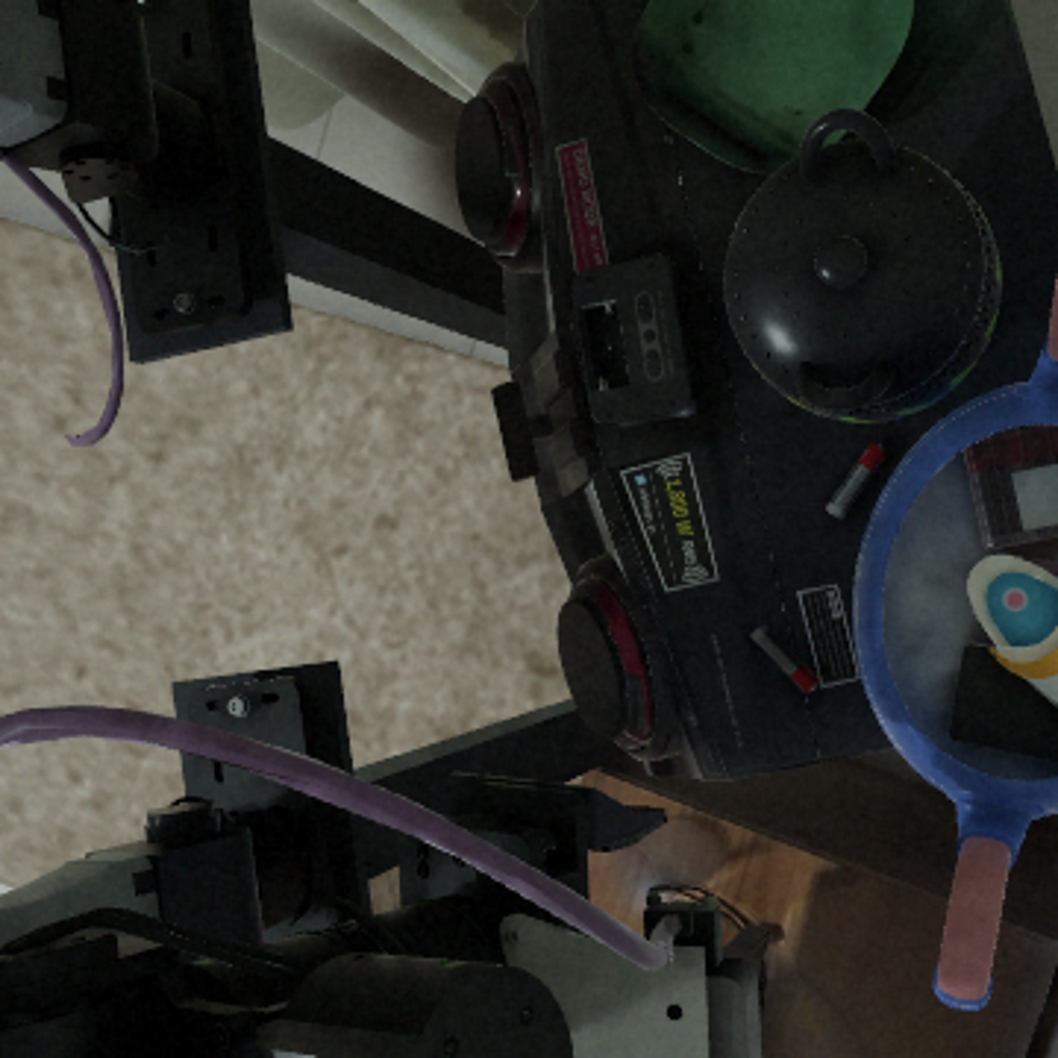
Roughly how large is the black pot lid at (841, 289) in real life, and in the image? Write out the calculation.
Actual size: about 11.8 cm
Edge pixels: (768, 378), (940, 169)
Apparent size = sqrt((940 - 768)^2 + (378 - 169)^2) = 271 px
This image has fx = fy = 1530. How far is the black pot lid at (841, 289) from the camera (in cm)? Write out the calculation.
Distance from the camera = focal length * actual size / apparent size = 1530 * 11.8 / 271 = 66.6 cm
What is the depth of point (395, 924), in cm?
47.8
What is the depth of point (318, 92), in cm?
207.9
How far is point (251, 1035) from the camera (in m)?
0.39
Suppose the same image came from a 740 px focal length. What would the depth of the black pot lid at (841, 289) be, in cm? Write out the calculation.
Distance from the camera = focal length * actual size / apparent size = 740 * 11.8 / 271 = 32.2 cm
